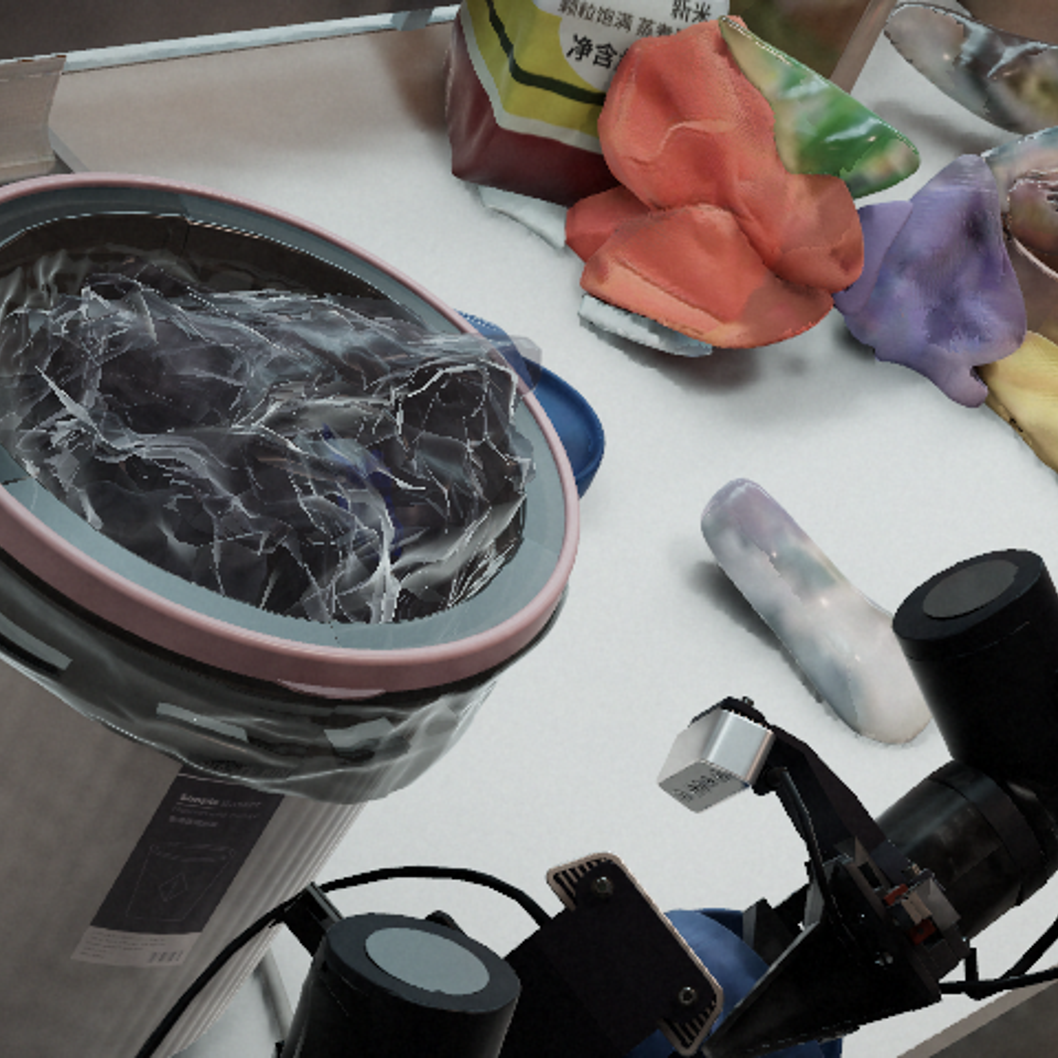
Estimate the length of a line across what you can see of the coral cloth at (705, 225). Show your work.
Actual size ≈ 16.7 cm
Endpoints: (606, 98), (792, 336)
Apparent size = sqrt((792 - 606)^2 + (336 - 98)^2) = 302 px
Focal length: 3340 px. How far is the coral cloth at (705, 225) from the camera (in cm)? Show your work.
Depth = focal length * actual size / apparent size = 3340 * 16.7 / 302 = 184.7 cm
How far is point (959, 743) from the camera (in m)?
1.242
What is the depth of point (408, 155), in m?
1.853
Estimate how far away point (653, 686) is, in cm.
160.0
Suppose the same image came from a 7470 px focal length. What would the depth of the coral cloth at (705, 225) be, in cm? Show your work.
Depth = focal length * actual size / apparent size = 7470 * 16.7 / 302 = 413.1 cm
